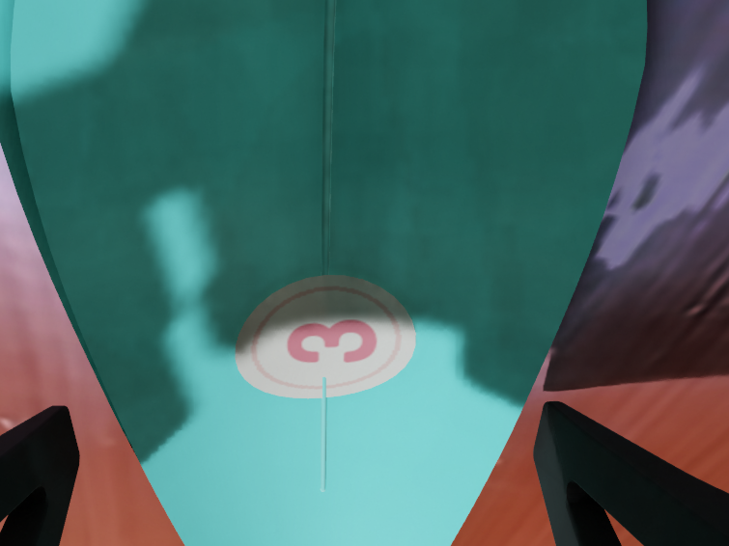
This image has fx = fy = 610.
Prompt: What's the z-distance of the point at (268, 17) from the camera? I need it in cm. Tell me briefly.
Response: From the viewpoint of this photo, the point at (268, 17) is 7.1 centimetres away.

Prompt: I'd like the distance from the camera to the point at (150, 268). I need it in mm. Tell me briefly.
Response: Measured from the camera, the point at (150, 268) is 87 millimetres away.

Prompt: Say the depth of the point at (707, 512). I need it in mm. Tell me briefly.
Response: Measured from the camera, the point at (707, 512) is 76 millimetres away.

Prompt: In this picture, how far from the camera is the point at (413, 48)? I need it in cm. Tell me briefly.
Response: The point at (413, 48) sits 7.7 centimetres from the camera.

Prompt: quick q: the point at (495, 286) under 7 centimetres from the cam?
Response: no

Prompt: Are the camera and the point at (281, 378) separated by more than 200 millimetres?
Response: no

